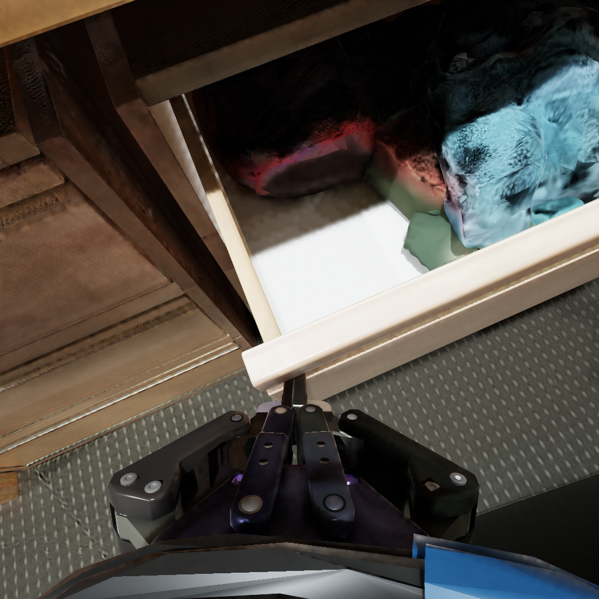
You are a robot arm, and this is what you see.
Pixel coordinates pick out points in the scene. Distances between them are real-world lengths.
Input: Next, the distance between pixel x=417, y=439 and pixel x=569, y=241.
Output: About 75.0 centimetres
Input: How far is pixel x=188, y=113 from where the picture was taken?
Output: About 29.5 centimetres
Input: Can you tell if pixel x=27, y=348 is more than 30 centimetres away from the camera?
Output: Yes
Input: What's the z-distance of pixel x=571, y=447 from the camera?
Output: About 79.1 centimetres
